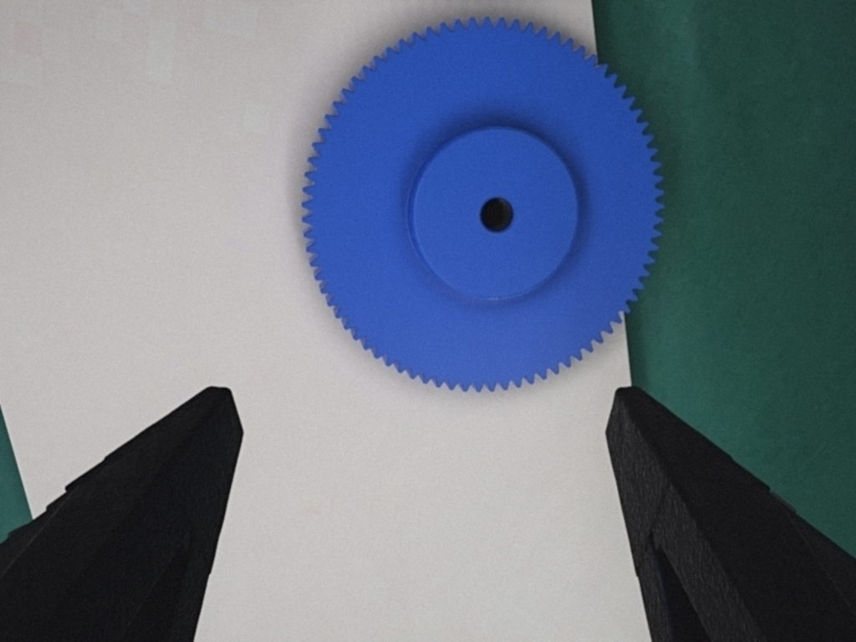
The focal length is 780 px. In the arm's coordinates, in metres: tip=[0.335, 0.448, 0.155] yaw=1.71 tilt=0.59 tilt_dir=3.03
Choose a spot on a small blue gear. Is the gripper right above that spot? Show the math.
Small blue gear: at (442, 152)
Where the gripper would land: (351, 291)
Offset right in the picture ≈ 0.027 m
Offset up in the picture ≈ 0.044 m
Picture right, in the arm's axes = (cos(yaw), sin(yaw)) = (cos(1.71), sin(1.71)) = (-0.139, 0.990)
Picture up, in the arm's axes = (-sin(yaw), cos(yaw)) = (-0.990, -0.139)
Move = offset right × picture right + offset up × picture up = 0.027 × (-0.139, 0.990) + 0.044 × (-0.990, -0.139) = (-0.047, 0.021) m
New position = tip + move = (0.335, 0.448) + (-0.047, 0.021) = (0.288, 0.469) m
Distance to move = √((-0.047)² + 0.021²) = 0.051 m
Lined up (within 0.02 m)? 0.051 ≥ 0.02, so no
